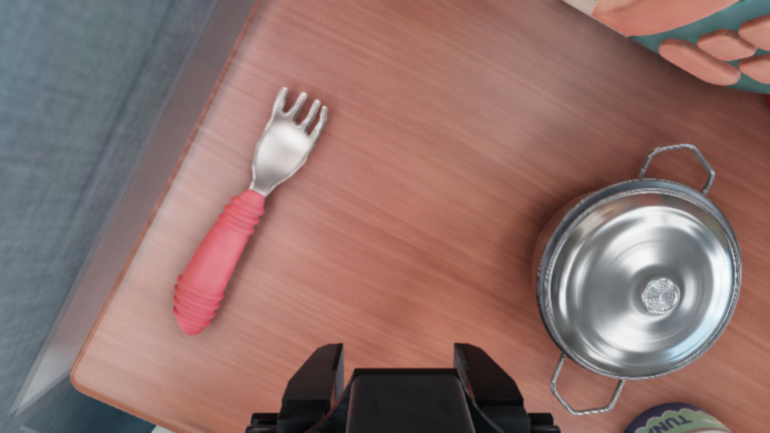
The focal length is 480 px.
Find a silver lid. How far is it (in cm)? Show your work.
Position in the image: (666, 265)
Edges: (570, 355), (714, 211)
Size in the image = sqrt((714 - 570)^2 + (355 - 211)^2) = 204 px
True size ≈ 9.4 cm
Depth = focal length * true size / size in the image = 480 * 9.4 / 204 = 22.1 cm
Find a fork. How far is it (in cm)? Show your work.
Position in the image: (207, 272)
Edges: (181, 329), (294, 122)
Size in the image = sqrt((294 - 181)^2 + (329 - 122)^2) = 236 px
True size ≈ 12.0 cm
Depth = focal length * true size / size in the image = 480 * 12.0 / 236 = 24.4 cm
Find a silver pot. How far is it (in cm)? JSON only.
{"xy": [589, 199], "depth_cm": 22.1}
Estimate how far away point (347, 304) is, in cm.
26.1
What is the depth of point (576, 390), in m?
0.273
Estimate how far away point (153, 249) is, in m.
0.252
